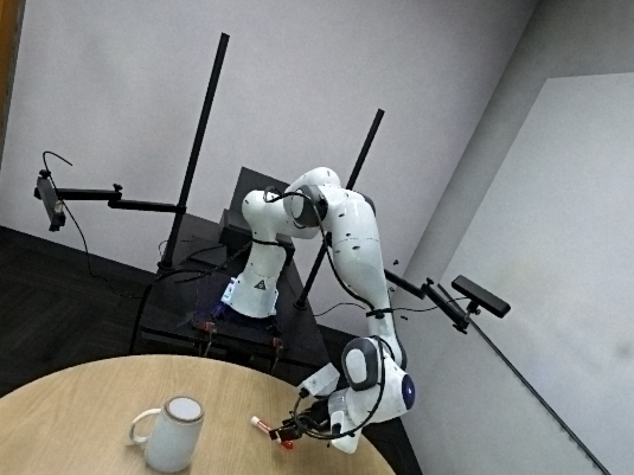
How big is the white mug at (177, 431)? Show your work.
Physical size ≈ 13.6 cm
Opposite edges: (144, 450), (203, 418)
Size in the image = √((203 − 144)² + (450 − 418)²) = 67 px
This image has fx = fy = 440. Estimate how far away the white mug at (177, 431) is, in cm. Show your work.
Distance = focal length × physical size / size in the image = 440 × 13.6 / 67 = 89.3 cm
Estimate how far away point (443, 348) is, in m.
2.424
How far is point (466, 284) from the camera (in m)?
1.245
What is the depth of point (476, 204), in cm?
258.3
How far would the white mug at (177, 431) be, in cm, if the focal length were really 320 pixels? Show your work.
Distance = focal length × physical size / size in the image = 320 × 13.6 / 67 = 65.0 cm
